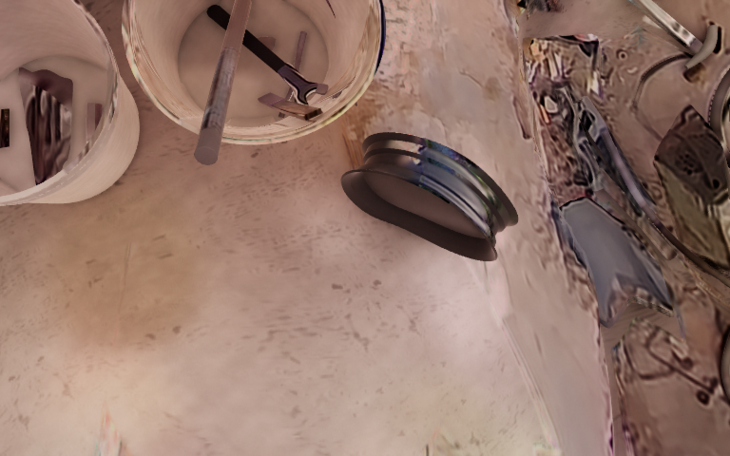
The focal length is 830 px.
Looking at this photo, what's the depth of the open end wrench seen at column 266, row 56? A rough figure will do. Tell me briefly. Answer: Around 1.3 m.
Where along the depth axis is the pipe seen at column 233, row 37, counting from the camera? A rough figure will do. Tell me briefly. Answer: Roughly 1.2 m.
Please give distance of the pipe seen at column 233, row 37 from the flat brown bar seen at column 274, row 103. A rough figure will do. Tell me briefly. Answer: Best guess: 0.1 m.
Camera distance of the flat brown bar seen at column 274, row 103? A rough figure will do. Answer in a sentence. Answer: That's 1.3 m.
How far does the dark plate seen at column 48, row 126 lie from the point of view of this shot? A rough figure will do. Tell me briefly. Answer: 1.3 m from the camera.
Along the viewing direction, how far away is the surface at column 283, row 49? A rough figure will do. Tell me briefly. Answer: Estimated at 1.4 m.
